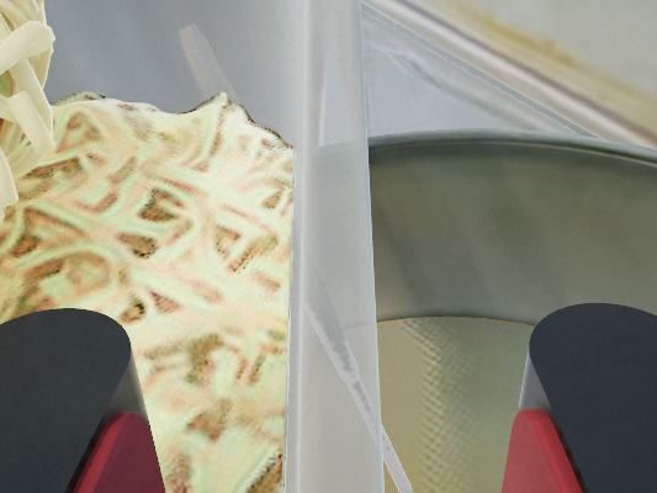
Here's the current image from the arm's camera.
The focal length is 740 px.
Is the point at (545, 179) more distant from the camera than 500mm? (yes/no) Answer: No
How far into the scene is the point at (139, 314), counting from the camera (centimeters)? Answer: It's 17.5cm away.
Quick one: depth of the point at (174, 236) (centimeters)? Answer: Its depth is about 19.6cm.
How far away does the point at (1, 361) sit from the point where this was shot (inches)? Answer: Close to 4.2in.
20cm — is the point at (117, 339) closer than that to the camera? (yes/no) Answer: Yes
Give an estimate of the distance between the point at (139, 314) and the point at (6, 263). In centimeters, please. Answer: It comes to 3.7cm.
